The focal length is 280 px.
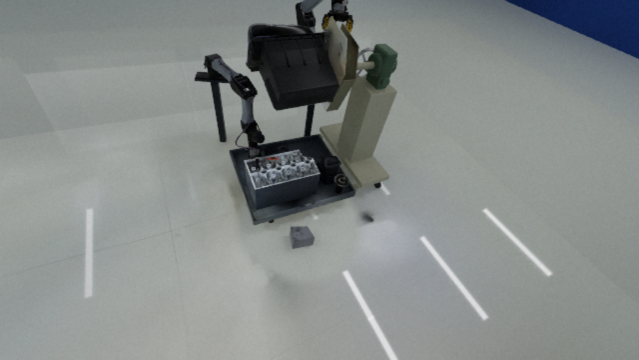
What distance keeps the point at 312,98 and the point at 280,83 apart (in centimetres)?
18.0

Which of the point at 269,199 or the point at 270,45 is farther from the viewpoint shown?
the point at 269,199

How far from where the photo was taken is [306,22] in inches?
61.37

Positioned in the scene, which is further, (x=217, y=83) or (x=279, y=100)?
(x=217, y=83)

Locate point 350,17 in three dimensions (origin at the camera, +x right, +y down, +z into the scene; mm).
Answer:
(156, -805, 1373)

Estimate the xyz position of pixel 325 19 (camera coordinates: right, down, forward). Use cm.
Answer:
(3.2, -78.5, 135.6)

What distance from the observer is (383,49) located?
4.701 feet

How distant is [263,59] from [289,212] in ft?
2.64

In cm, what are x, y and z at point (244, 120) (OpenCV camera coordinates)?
(-44.0, -34.7, 161.4)

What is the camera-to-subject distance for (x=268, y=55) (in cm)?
119.7

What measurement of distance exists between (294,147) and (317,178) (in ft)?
1.53

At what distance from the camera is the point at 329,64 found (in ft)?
4.31

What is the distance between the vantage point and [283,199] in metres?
1.62

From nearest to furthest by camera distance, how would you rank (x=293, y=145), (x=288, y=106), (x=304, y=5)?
1. (x=288, y=106)
2. (x=304, y=5)
3. (x=293, y=145)

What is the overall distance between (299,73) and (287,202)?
74.7cm

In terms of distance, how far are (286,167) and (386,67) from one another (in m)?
0.77

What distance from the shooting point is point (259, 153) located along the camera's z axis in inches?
68.04

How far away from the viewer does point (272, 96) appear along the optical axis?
1253 millimetres

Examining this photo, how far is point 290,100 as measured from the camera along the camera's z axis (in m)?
1.25

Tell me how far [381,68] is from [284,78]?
0.56 metres

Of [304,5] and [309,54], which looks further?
[304,5]

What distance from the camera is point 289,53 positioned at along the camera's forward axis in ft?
4.06

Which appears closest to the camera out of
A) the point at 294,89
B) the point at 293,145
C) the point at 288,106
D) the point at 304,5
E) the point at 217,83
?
the point at 294,89
